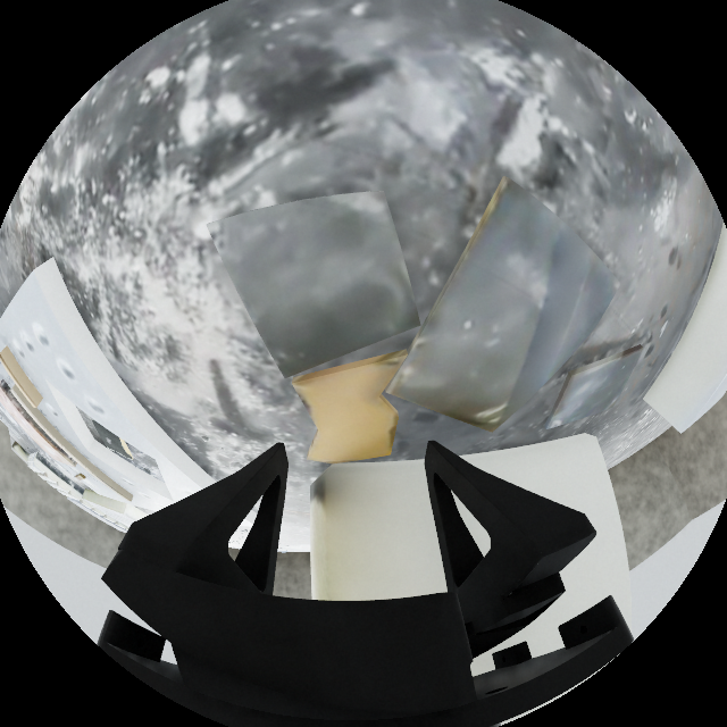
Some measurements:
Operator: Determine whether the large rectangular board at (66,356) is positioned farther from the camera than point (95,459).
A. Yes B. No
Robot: B. No
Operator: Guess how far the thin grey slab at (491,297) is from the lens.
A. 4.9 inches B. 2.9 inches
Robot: B. 2.9 inches
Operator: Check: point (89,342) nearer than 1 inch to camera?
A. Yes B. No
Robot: B. No
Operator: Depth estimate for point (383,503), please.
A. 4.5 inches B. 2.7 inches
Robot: A. 4.5 inches
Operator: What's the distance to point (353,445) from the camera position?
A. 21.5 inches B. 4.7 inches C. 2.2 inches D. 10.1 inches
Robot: B. 4.7 inches
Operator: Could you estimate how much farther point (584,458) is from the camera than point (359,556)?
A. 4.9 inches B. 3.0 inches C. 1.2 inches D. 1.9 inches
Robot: C. 1.2 inches
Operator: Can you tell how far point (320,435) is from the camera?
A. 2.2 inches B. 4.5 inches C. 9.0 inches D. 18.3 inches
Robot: B. 4.5 inches
